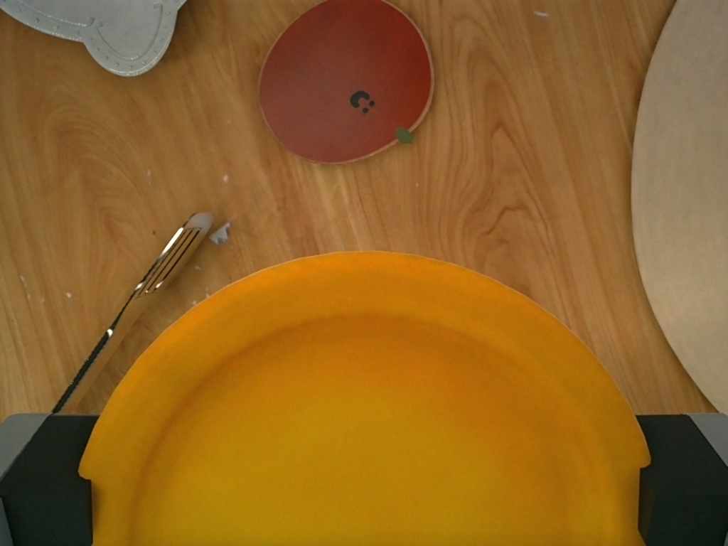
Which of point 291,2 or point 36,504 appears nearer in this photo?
point 36,504

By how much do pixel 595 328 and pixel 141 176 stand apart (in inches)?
9.52

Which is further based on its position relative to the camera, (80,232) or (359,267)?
(80,232)

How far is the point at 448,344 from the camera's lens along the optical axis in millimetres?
76

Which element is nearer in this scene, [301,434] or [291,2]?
[301,434]

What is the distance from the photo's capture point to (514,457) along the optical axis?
78 millimetres

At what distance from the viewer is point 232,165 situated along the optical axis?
0.353 metres

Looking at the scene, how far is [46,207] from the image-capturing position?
362mm

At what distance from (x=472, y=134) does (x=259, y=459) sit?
0.288 m

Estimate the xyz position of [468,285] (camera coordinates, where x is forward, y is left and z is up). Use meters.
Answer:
(0.073, -0.011, -0.001)

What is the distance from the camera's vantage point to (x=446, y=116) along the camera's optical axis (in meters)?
0.344

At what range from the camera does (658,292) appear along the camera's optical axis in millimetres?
334

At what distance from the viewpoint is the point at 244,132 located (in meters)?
0.352

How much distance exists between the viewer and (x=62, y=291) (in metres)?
0.363

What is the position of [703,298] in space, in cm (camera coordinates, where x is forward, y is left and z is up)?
(32.5, -15.9, -1.2)

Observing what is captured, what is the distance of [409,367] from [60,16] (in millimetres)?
324

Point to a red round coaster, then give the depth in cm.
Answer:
[362,82], 34.3 cm
